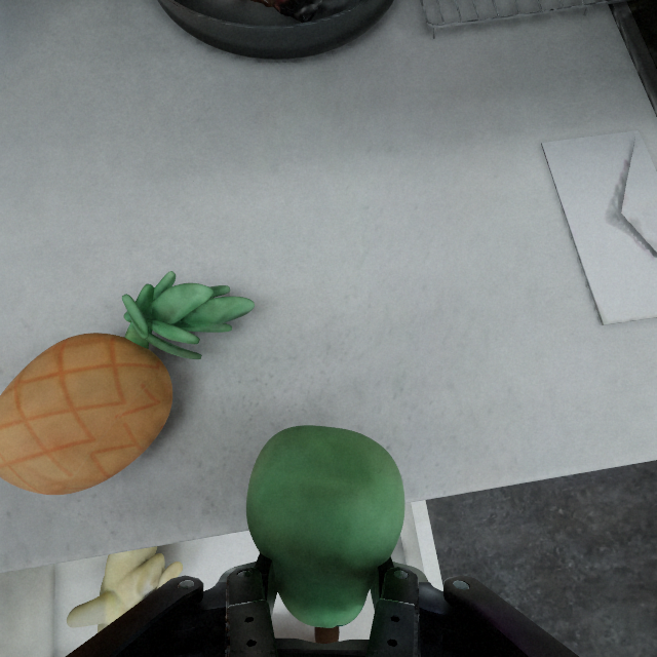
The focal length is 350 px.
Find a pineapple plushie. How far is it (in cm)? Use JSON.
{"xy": [81, 441], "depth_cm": 17.7}
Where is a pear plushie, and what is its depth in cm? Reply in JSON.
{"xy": [319, 515], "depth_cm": 12.3}
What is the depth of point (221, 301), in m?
0.222
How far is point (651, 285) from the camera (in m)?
0.275
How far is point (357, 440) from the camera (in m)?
0.154
